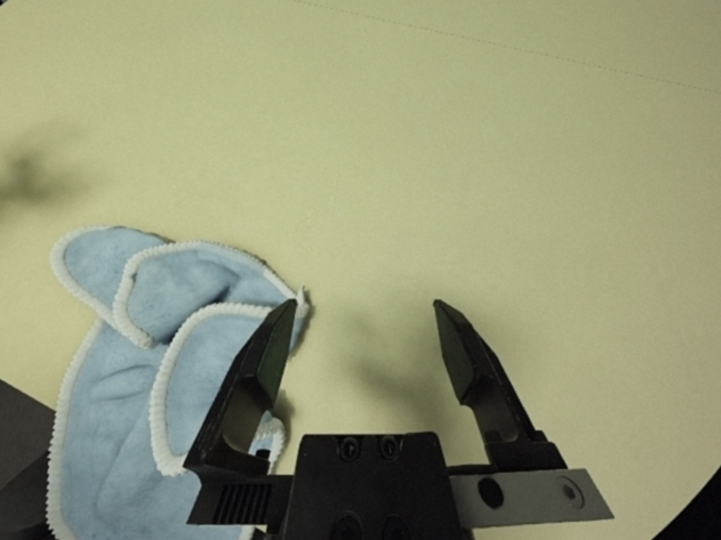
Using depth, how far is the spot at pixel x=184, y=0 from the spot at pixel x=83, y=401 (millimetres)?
about 584 millimetres
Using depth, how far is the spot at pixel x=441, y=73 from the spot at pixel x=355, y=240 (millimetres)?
about 269 millimetres
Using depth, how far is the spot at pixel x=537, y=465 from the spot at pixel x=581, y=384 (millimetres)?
about 193 millimetres
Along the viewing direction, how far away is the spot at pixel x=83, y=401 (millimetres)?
about 191 millimetres
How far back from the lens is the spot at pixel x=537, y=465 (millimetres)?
about 64 millimetres
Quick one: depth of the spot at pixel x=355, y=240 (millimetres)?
about 233 millimetres
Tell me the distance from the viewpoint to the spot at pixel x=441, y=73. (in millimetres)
about 296 millimetres
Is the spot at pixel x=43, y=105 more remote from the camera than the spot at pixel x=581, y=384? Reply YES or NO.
YES
